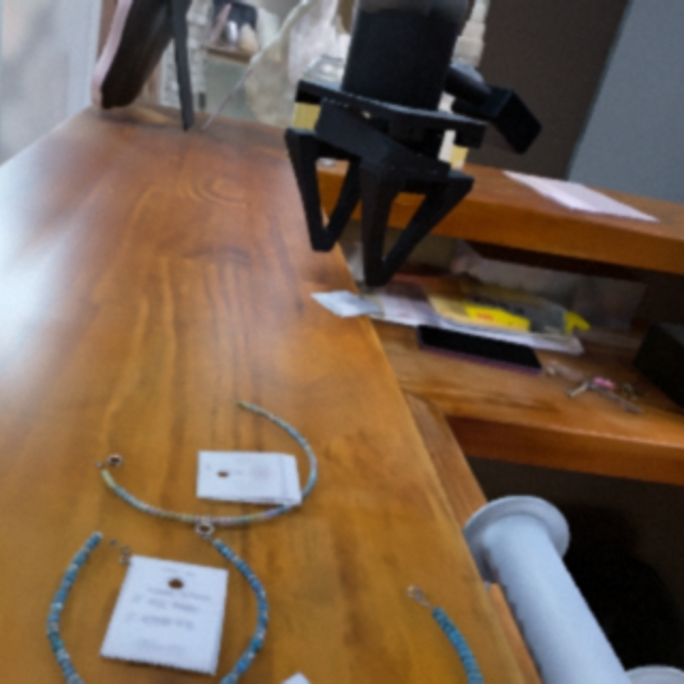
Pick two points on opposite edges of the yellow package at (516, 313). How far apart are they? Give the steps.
Physical size ~ 21.5 cm
Edge pixels: (427, 284), (570, 332)
Apparent size = sqrt((570 - 427)**2 + (332 - 284)**2) = 151 px
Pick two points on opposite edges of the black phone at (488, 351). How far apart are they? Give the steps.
Physical size ~ 16.4 cm
Edge pixels: (417, 336), (540, 362)
Apparent size = sqrt((540 - 417)**2 + (362 - 336)**2) = 126 px
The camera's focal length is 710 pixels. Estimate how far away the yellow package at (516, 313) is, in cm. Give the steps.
Distance = focal length * physical size / apparent size = 710 * 21.5 / 151 = 101.1 cm
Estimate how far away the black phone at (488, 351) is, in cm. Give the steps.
Distance = focal length * physical size / apparent size = 710 * 16.4 / 126 = 92.4 cm
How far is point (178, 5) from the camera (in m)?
0.905
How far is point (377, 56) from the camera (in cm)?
37.2
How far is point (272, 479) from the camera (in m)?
0.262
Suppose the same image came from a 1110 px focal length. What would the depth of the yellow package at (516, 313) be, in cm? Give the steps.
Distance = focal length * physical size / apparent size = 1110 * 21.5 / 151 = 158.0 cm
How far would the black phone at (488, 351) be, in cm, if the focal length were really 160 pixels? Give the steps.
Distance = focal length * physical size / apparent size = 160 * 16.4 / 126 = 20.8 cm
